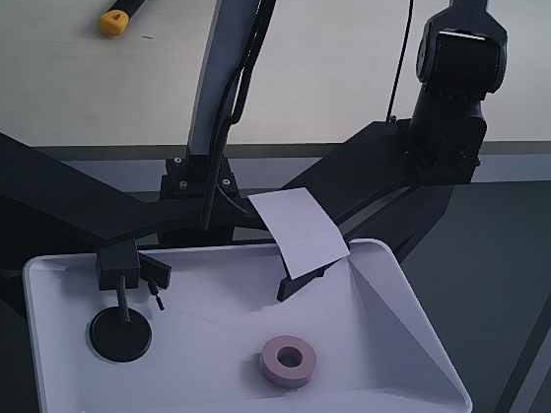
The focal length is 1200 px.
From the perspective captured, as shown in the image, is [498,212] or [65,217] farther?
[498,212]

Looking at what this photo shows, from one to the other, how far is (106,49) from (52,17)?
0.098 meters

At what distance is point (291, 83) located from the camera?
161.5 centimetres

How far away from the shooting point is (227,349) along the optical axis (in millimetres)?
1300

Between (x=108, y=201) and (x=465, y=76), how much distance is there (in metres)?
0.438

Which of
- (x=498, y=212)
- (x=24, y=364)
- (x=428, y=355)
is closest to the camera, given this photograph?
(x=428, y=355)

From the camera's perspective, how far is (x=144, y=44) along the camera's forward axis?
1624 mm

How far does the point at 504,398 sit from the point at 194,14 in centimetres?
94.1

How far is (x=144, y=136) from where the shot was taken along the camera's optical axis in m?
1.490

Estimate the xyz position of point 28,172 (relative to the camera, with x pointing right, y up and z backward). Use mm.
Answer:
(-284, 38, -1378)

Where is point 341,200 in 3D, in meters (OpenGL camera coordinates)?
(0.079, 0.007, -1.429)

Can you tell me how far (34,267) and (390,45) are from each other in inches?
25.88

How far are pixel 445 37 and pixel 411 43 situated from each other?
1.065ft

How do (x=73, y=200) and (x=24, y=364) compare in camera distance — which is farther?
(x=24, y=364)

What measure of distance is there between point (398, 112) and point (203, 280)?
402mm

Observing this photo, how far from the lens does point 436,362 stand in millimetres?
1266

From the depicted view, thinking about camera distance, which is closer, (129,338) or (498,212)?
(129,338)

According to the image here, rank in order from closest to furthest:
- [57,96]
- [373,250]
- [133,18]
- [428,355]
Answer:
[428,355]
[373,250]
[57,96]
[133,18]

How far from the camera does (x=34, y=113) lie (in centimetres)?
148.8

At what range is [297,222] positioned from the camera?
1.386 metres

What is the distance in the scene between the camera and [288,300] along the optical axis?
1.366 meters

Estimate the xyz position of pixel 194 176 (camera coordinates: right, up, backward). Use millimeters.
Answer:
(-94, 34, -1398)

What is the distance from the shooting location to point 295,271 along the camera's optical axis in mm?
1349
